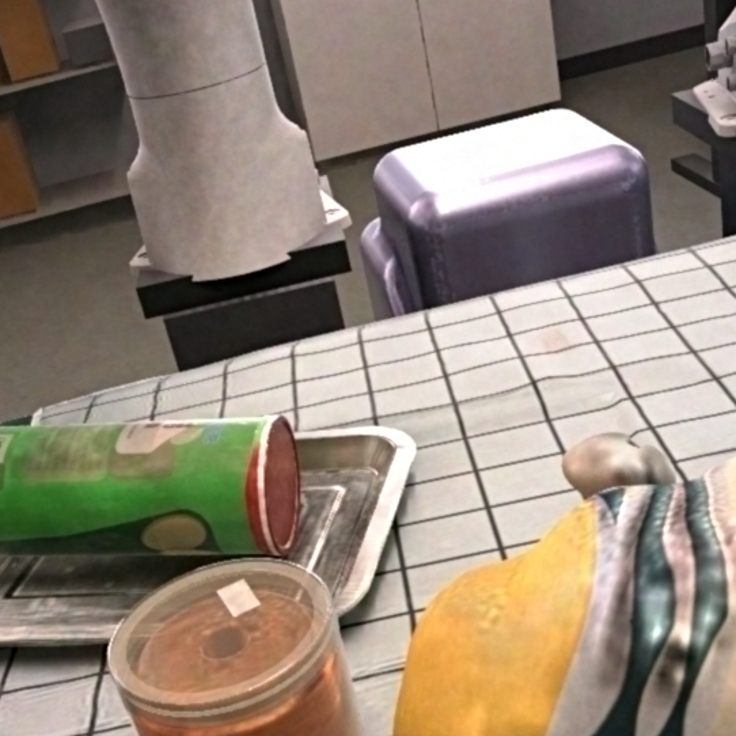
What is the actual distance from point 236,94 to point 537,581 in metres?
0.613

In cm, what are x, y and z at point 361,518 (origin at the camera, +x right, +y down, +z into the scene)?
(-0.3, 7.6, 57.2)

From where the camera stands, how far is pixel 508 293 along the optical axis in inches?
31.44

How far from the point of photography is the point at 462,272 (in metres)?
0.970

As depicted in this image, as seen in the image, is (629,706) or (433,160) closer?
(629,706)

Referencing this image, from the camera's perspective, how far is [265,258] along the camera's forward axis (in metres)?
0.905

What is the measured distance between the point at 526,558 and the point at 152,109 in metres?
0.614

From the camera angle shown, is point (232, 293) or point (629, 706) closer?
point (629, 706)

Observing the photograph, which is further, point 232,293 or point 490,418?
point 232,293

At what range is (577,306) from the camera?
2.475ft

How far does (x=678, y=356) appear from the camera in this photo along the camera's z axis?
666mm

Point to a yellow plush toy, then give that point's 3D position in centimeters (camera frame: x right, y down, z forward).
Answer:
[520,675], at (4.4, 8.9, 32.7)

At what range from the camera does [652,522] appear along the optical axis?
1.080ft

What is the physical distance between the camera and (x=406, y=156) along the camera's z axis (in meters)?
1.079

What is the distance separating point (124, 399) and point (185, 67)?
25.5 centimetres

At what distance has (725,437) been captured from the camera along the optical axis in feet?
1.890

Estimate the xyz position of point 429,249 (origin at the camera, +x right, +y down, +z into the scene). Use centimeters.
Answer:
(5.1, -9.7, 96.3)

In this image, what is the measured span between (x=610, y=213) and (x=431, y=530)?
1.618ft

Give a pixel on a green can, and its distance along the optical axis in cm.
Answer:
(182, 511), 52.6 cm
